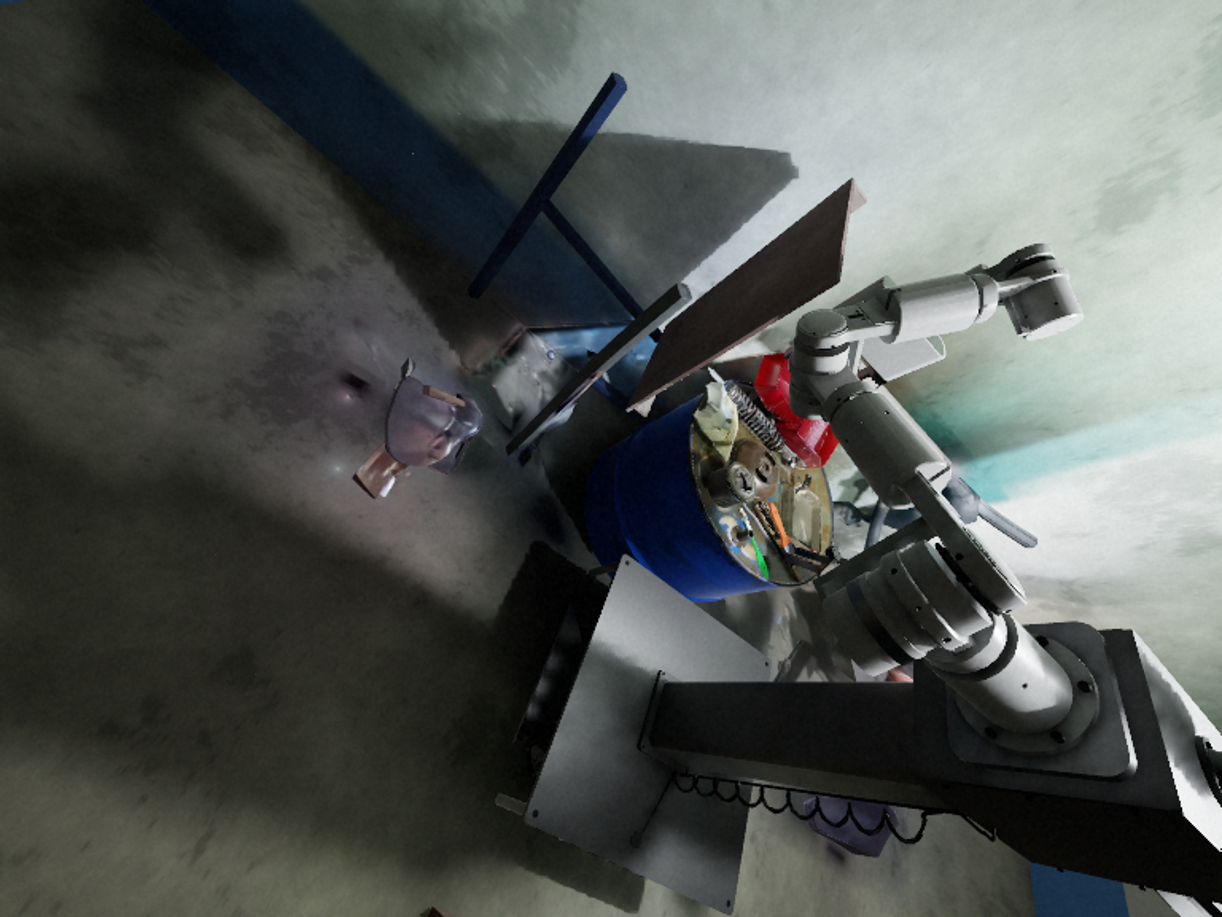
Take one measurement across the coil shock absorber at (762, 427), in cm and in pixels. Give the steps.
True size: about 39.1 cm
Edge pixels: (708, 367), (800, 469)
Size in the image = sqrt((800 - 708)^2 + (469 - 367)^2) = 137 px
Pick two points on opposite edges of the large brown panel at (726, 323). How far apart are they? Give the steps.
True size: about 53.4 cm
Edge pixels: (630, 400), (848, 228)
Size in the image = sqrt((848 - 630)^2 + (400 - 228)^2) = 278 px
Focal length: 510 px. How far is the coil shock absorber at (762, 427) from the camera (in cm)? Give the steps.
Depth = focal length * true size / size in the image = 510 * 39.1 / 137 = 145.6 cm
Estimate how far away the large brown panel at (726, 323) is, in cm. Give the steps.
Depth = focal length * true size / size in the image = 510 * 53.4 / 278 = 98.0 cm
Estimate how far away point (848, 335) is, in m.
0.638
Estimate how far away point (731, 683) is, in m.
1.033
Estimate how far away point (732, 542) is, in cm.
121.9
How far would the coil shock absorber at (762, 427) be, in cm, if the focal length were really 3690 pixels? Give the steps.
Depth = focal length * true size / size in the image = 3690 * 39.1 / 137 = 1053.1 cm
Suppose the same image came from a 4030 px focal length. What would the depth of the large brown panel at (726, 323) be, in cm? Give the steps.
Depth = focal length * true size / size in the image = 4030 * 53.4 / 278 = 774.1 cm
